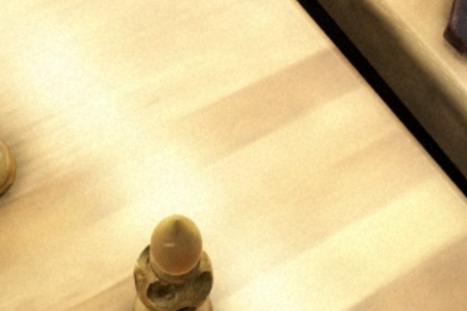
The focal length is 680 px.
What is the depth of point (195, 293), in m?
0.20
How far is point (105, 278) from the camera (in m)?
0.26
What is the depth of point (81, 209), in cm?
27.6
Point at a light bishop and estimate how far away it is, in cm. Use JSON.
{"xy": [175, 273], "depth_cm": 19.2}
